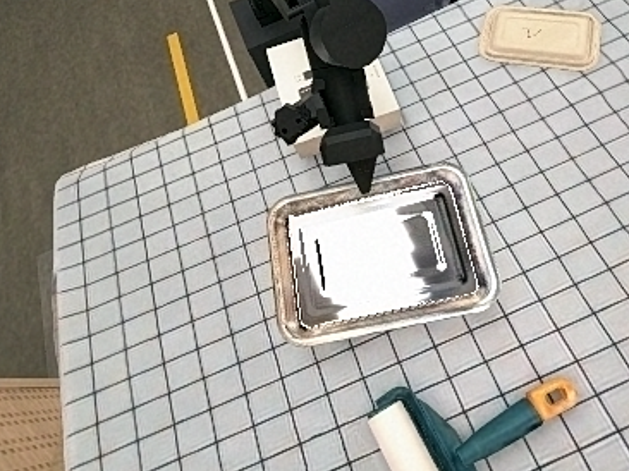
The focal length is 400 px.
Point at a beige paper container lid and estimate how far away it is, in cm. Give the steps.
Position in the image: (523, 47)
Opposite edges: (481, 30), (599, 43)
Size in the image = √((599 - 481)² + (43 - 30)²) = 119 px
True size ≈ 18.2 cm
Distance = focal length × true size / size in the image = 400 × 18.2 / 119 = 61.2 cm
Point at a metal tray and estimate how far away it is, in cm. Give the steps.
Position in the image: (423, 241)
Opposite edges: (271, 275), (486, 231)
Size in the image = √((486 - 271)² + (275 - 231)²) = 219 px
True size ≈ 25.5 cm
Distance = focal length × true size / size in the image = 400 × 25.5 / 219 = 46.6 cm
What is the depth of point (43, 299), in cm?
141.4
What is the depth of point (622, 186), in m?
0.54
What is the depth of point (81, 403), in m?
0.52
